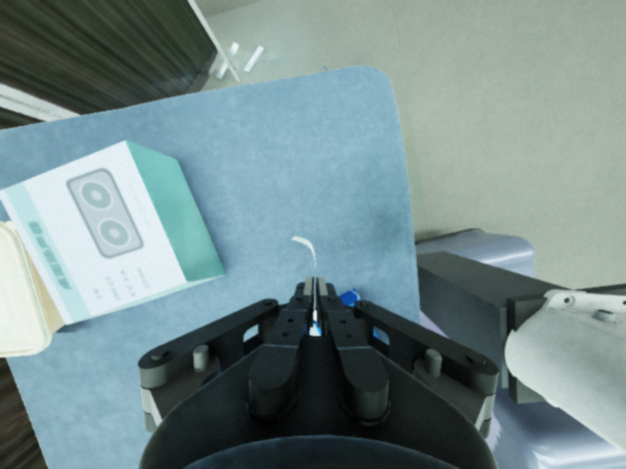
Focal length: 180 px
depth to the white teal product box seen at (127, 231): 8.1 inches
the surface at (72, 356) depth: 12.1 inches
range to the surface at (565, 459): 10.9 inches
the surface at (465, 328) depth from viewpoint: 14.2 inches
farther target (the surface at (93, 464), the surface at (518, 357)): The surface at (93, 464)
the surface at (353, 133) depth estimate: 10.0 inches
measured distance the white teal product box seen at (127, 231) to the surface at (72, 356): 12.0 inches
